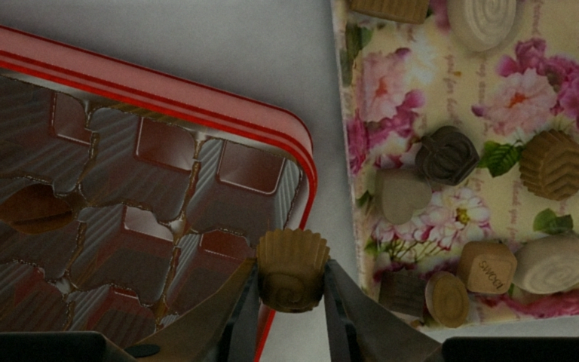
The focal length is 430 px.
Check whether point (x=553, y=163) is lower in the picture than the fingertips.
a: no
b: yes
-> a
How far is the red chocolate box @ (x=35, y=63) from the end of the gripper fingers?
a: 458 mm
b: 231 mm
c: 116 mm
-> c
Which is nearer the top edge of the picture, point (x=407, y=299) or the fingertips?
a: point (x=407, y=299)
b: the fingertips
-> b
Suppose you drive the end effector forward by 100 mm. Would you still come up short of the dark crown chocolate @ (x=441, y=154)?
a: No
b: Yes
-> a
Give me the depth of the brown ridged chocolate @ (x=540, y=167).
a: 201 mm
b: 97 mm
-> a
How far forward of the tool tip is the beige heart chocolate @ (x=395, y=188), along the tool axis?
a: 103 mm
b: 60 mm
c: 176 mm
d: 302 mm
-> b
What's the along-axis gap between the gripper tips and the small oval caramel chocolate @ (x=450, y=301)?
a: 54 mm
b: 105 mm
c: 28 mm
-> c
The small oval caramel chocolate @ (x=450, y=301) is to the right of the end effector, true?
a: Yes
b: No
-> a
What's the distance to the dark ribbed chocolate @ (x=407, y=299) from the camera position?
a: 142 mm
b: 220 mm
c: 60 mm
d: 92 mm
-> b
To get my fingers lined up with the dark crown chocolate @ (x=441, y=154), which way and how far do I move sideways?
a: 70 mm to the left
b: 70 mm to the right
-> b
